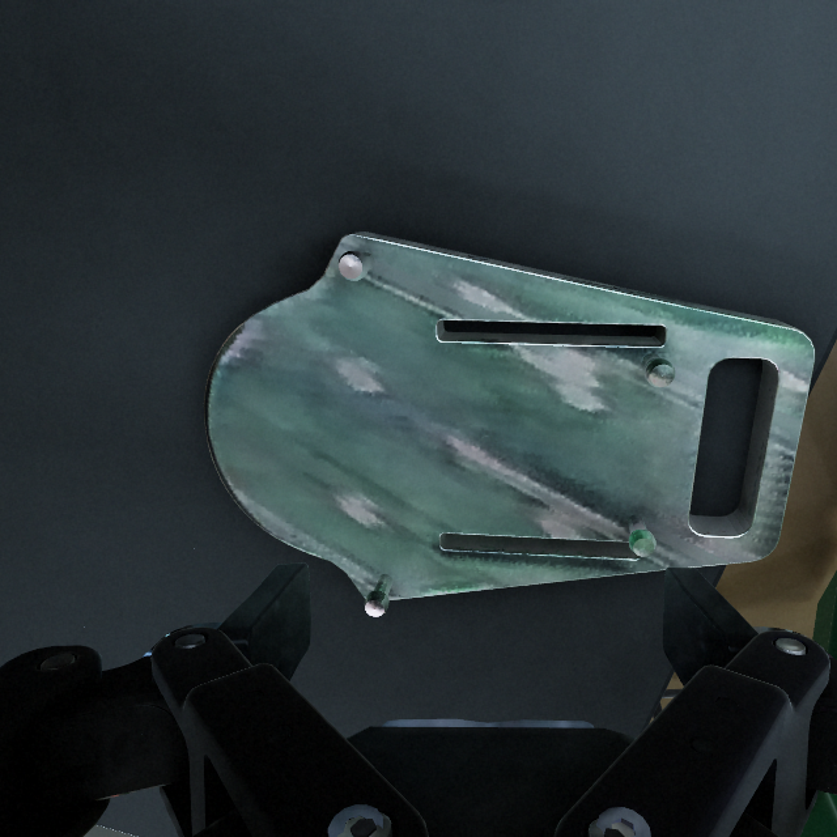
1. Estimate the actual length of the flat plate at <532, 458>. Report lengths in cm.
28.2 centimetres.
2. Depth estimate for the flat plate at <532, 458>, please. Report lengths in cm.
28.8 centimetres.
